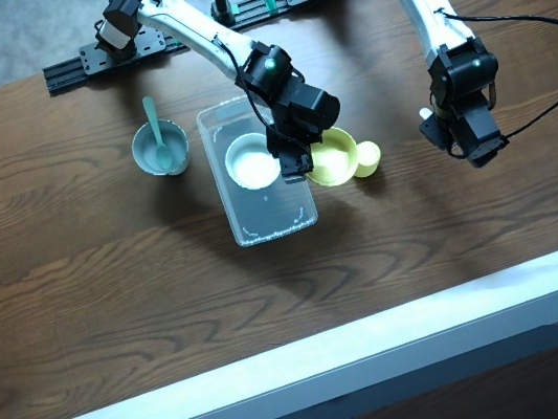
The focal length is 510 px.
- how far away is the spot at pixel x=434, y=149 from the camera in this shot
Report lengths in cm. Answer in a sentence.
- The depth of the spot at pixel x=434, y=149 is 121.5 cm.
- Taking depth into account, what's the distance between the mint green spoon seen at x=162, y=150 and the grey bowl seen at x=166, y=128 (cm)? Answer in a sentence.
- The grey bowl seen at x=166, y=128 lies at a distance from the mint green spoon seen at x=162, y=150 of about 5.0 cm.
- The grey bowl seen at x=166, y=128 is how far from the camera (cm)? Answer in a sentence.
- Relative to the camera, the grey bowl seen at x=166, y=128 sits at a depth of 111.0 cm.
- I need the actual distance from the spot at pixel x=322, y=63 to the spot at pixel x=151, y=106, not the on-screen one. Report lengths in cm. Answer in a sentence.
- Between the spot at pixel x=322, y=63 and the spot at pixel x=151, y=106, the distance is 43.3 cm.
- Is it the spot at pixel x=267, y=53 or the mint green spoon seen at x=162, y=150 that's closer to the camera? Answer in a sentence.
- Comparing how far the spot at pixel x=267, y=53 and the mint green spoon seen at x=162, y=150 are from the camera, the nearer is the spot at pixel x=267, y=53.
